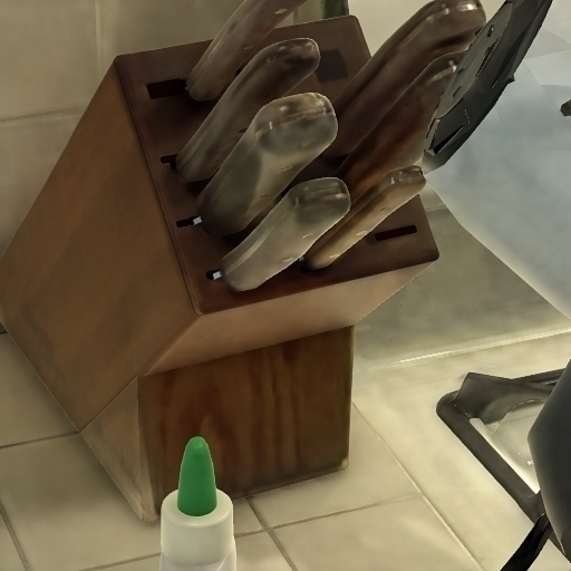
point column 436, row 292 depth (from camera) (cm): 102.4
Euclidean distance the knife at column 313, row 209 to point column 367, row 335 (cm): 35.6
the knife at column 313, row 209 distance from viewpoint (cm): 66.6
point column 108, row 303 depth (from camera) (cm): 84.3
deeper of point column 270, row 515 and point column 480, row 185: point column 270, row 515
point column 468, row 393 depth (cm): 97.7
